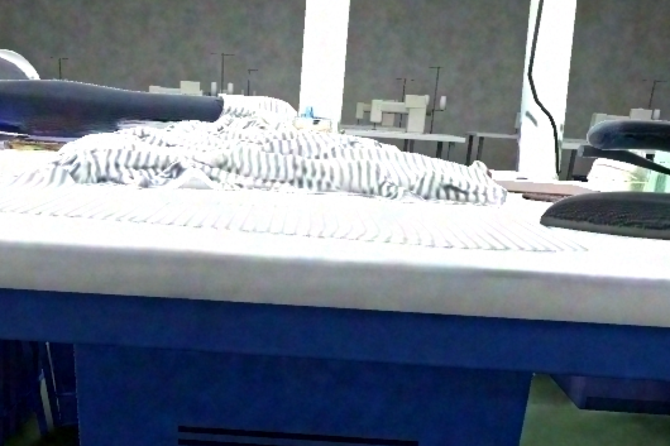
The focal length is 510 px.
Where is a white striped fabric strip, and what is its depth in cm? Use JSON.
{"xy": [445, 229], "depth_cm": 52.0}
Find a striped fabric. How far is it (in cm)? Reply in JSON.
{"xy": [320, 178], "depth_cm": 71.8}
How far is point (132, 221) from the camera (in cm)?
48.2
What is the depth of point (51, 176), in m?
0.631
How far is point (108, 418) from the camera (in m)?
0.854
